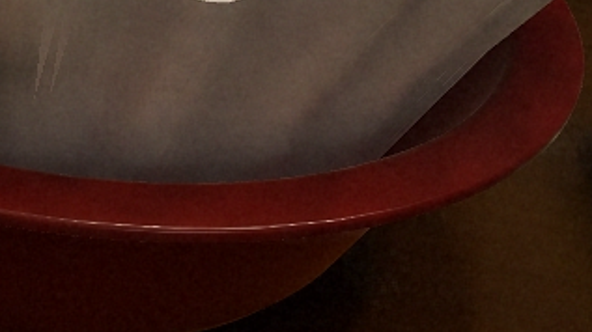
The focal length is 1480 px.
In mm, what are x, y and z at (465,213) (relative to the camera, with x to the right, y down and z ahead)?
(29, 8, 257)

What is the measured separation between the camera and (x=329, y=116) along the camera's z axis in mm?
185

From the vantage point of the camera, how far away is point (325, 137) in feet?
0.62

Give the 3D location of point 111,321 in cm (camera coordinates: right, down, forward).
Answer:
(-2.4, 2.0, 19.2)

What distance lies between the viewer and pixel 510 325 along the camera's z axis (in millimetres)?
232

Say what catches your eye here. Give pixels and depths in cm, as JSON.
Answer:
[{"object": "red dish", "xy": [45, 269], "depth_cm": 17.8}]

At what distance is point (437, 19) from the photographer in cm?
17.2

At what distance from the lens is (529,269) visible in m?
0.25

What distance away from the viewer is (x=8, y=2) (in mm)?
146

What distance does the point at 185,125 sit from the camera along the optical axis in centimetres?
17.2

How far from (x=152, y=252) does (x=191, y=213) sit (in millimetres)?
18

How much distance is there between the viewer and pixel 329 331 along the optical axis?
8.68 inches
